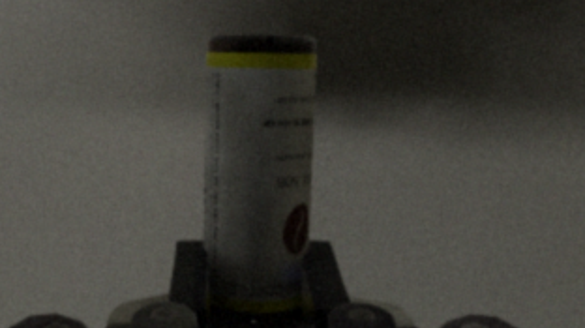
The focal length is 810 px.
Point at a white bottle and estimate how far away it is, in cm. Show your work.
Pixel: (237, 147)
Opposite edges: (204, 189), (310, 192)
Apparent span = √((310 - 204)² + (192 - 189)²) = 106 px
Physical span ≈ 2.3 cm
Distance = focal length × physical span / apparent span = 810 × 2.3 / 106 = 17.6 cm
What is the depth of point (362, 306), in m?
0.149
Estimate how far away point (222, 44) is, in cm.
16.8
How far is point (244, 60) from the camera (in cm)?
16.5
